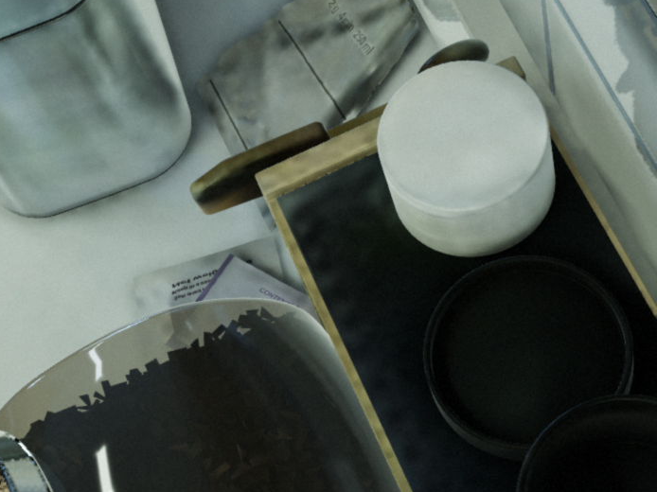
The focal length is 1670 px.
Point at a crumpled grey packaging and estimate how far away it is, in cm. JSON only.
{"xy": [321, 38], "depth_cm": 92.8}
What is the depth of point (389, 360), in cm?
63.1
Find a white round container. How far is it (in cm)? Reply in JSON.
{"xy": [447, 118], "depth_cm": 62.6}
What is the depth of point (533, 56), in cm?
78.2
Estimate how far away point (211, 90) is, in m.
0.93
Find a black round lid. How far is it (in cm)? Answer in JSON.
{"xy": [496, 319], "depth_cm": 62.4}
